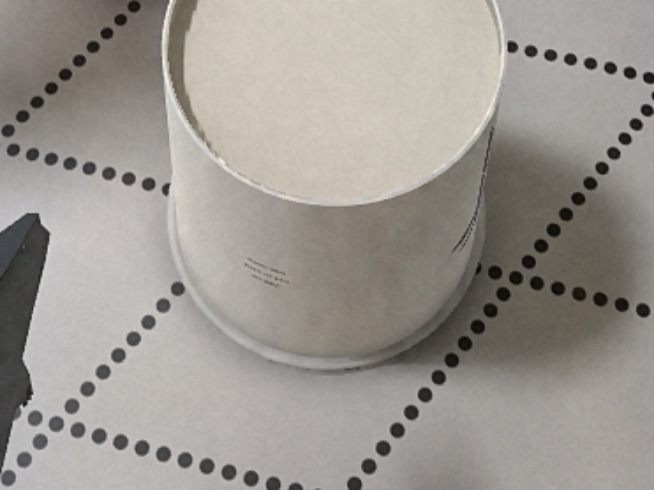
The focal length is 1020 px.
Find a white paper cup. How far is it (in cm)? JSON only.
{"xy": [297, 99], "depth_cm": 15.6}
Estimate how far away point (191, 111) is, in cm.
15.5
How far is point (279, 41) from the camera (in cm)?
15.9
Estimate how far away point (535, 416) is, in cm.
22.3
